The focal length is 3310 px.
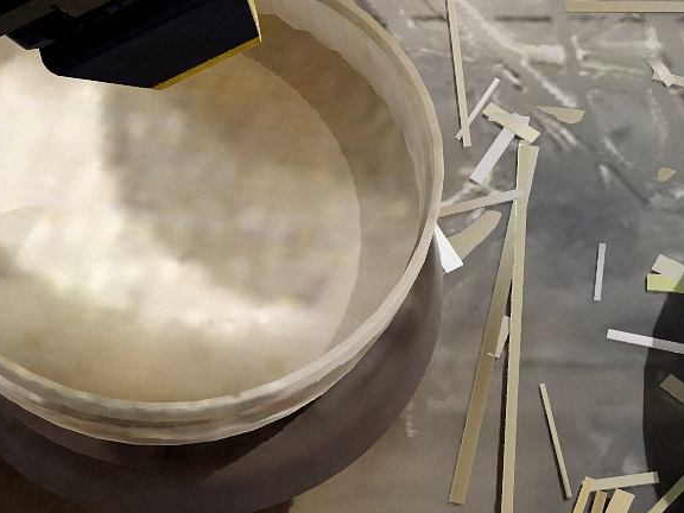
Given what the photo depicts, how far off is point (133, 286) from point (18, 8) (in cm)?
15.2

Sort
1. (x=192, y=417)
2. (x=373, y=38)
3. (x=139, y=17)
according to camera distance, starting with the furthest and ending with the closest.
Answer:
1. (x=373, y=38)
2. (x=192, y=417)
3. (x=139, y=17)

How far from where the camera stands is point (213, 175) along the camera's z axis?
3.298 feet

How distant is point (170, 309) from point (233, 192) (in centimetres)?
4.4

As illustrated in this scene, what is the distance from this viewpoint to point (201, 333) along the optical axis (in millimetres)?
977

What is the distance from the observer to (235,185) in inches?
39.49

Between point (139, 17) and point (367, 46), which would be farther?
point (367, 46)

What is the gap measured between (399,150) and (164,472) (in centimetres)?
12.3

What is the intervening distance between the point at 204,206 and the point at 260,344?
0.052m

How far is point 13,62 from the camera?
1021 mm

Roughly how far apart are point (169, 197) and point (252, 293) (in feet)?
0.140

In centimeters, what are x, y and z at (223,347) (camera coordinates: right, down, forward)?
(-3.5, 2.7, 97.4)

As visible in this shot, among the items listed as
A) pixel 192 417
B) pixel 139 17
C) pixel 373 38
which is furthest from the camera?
pixel 373 38

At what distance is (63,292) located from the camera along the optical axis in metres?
0.985

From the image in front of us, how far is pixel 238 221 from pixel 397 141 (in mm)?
54

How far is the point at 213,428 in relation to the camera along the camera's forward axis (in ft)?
3.094

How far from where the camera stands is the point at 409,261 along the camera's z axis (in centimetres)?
96.2

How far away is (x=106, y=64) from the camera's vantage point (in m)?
0.893

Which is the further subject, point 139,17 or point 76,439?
point 76,439

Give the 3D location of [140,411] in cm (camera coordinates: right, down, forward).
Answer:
(-5.7, 4.4, 93.2)

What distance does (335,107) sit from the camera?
39.99 inches

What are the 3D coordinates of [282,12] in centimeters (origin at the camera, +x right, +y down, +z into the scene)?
(-1.8, -7.5, 102.0)

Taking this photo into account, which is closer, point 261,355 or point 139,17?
point 139,17
